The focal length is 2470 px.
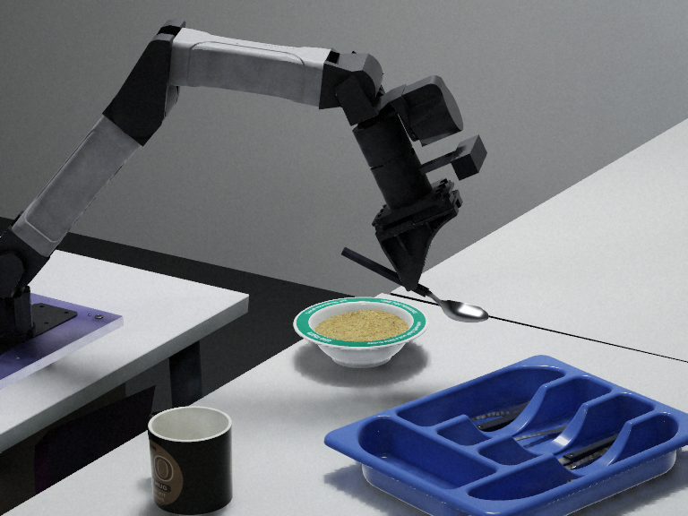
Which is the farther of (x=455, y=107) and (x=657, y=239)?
(x=657, y=239)

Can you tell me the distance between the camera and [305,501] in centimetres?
269.3

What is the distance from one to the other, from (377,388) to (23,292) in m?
0.45

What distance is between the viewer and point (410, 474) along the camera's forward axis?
264.4 centimetres

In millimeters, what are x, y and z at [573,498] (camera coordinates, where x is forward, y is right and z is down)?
(2640, 246, 257)

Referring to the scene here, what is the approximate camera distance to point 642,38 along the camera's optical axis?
4662 millimetres

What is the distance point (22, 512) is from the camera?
2677 millimetres

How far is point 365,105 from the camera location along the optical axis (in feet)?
9.34

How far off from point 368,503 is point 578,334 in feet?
1.77

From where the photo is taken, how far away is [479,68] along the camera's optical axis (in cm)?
488.2

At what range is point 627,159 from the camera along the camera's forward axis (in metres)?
3.76

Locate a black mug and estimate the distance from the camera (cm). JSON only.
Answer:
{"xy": [193, 469], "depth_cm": 264.4}

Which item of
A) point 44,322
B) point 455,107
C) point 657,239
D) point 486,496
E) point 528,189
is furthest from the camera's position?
point 528,189

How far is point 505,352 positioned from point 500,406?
17.6cm

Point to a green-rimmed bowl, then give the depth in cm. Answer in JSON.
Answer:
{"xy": [420, 322], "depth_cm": 304.4}

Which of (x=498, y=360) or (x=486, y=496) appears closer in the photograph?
(x=486, y=496)

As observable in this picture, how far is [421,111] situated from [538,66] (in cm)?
198.1

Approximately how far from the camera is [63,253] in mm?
3358

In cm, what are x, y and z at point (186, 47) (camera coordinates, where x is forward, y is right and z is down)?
(286.1, -18.2, -24.4)
